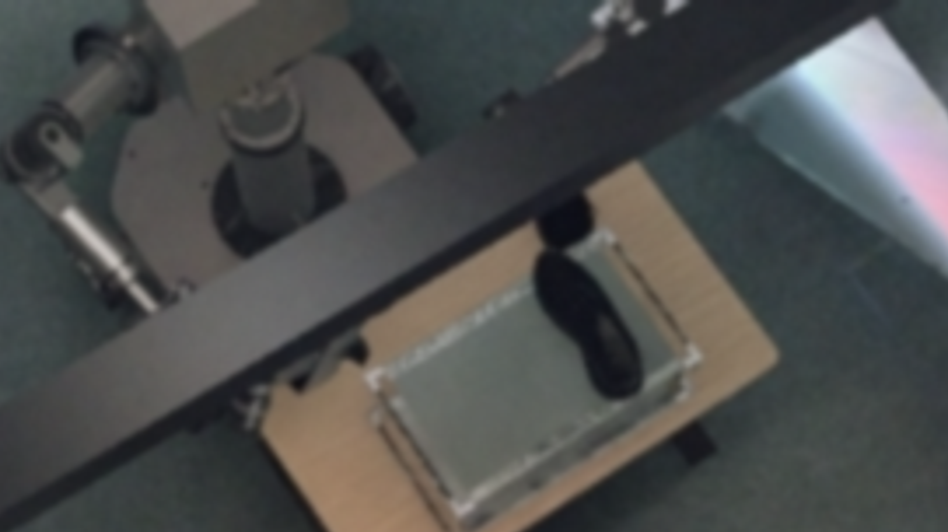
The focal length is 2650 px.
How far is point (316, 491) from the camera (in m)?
4.382
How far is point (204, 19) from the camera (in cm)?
391.5
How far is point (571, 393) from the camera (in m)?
4.228
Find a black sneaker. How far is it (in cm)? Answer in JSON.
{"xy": [613, 365], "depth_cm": 413.7}
